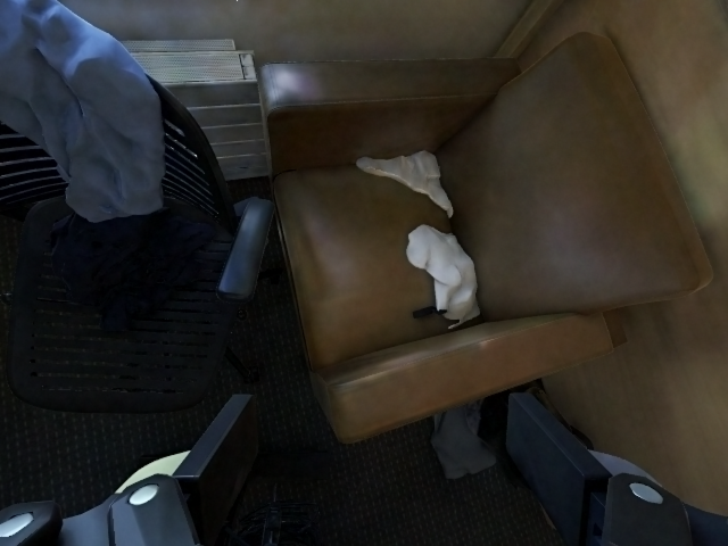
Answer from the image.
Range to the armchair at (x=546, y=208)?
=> Approx. 721 millimetres
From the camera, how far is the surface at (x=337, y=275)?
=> Approx. 856 millimetres
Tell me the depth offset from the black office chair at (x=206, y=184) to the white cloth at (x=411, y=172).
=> Approx. 436 millimetres
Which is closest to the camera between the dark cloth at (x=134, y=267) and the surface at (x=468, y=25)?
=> The dark cloth at (x=134, y=267)
